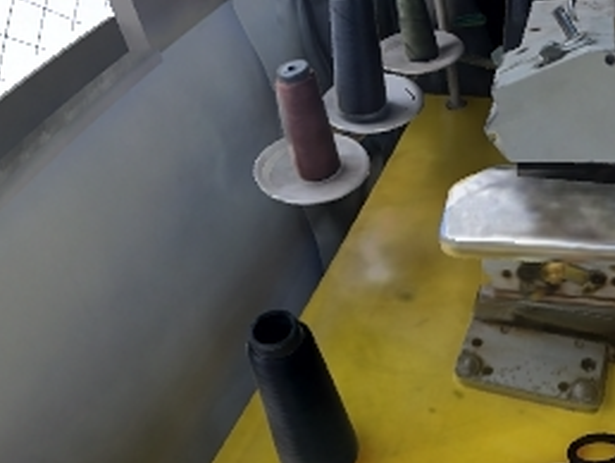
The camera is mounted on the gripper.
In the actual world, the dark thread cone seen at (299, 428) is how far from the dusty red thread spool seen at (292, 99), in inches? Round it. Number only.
12
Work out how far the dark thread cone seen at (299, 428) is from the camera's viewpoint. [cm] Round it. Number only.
42
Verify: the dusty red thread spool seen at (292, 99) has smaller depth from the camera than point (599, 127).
no
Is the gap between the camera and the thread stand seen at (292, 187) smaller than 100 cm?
yes
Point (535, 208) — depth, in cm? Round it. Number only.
46
